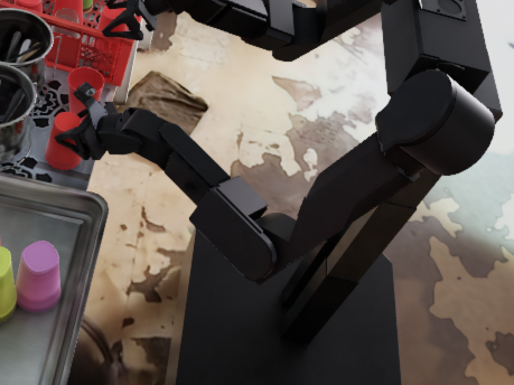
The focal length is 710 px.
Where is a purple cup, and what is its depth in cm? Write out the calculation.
Location: (36, 292)
Edges: (17, 276), (59, 276)
Size in the image = 59 - 17 = 42 px
Actual size: about 7.1 cm
Distance = focal length * actual size / size in the image = 710 * 7.1 / 42 = 120.0 cm
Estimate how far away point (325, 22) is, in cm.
144.2
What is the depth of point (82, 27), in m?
1.50
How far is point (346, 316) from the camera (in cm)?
198.9
